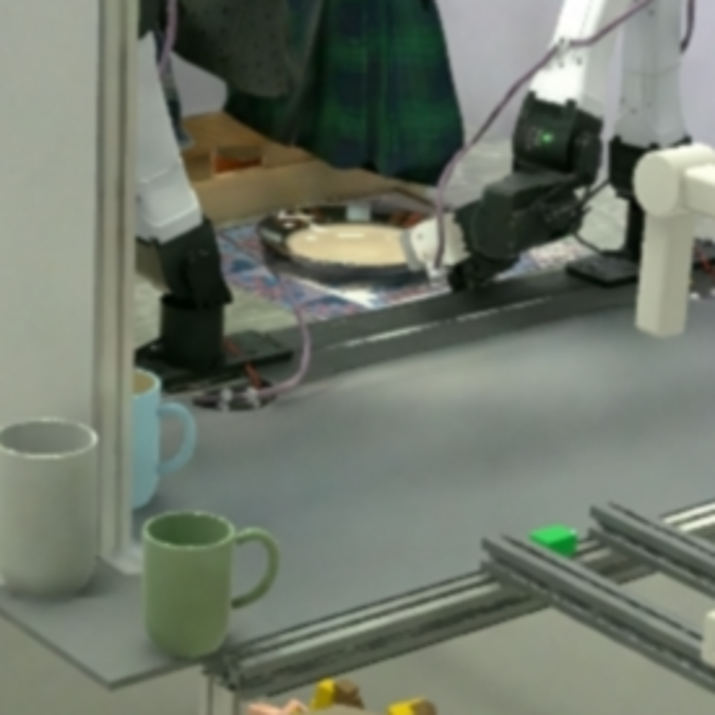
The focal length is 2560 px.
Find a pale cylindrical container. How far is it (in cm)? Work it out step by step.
Position in the image: (53, 500)
Opposite edges: (44, 418), (44, 594)
Apparent size = 594 - 418 = 176 px
Actual size: about 13.9 cm
Distance = focal length * actual size / apparent size = 2560 * 13.9 / 176 = 202.2 cm
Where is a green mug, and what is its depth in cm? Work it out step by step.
Position in the image: (185, 562)
Opposite edges: (211, 515), (211, 651)
Apparent size = 651 - 515 = 136 px
Actual size: about 10.2 cm
Distance = focal length * actual size / apparent size = 2560 * 10.2 / 136 = 192.0 cm
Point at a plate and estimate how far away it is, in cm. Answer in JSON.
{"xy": [352, 253], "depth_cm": 279.6}
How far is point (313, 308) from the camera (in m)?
2.642
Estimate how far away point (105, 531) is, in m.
2.051
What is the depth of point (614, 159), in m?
2.721
